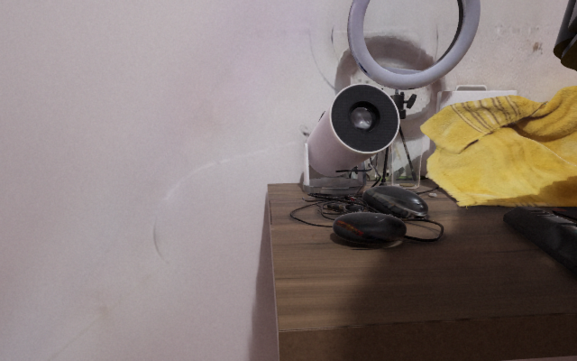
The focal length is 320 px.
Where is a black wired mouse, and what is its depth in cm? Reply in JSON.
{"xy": [391, 198], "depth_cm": 39.2}
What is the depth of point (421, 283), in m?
0.233
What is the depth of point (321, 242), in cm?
31.9
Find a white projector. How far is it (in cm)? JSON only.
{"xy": [363, 109], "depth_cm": 43.1}
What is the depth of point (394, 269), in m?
0.257
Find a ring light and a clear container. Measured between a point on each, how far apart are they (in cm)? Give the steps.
Ring light: pixel (383, 76), depth ≈ 56.0 cm
Clear container: pixel (408, 152), depth ≈ 55.1 cm
Offset across the image ≈ 14.1 cm
Depth offset = 56.0 − 55.1 = 0.9 cm
Distance = √(offset across the image² + depth offset²) = √(14.1² + 0.9²) = 14.1 cm
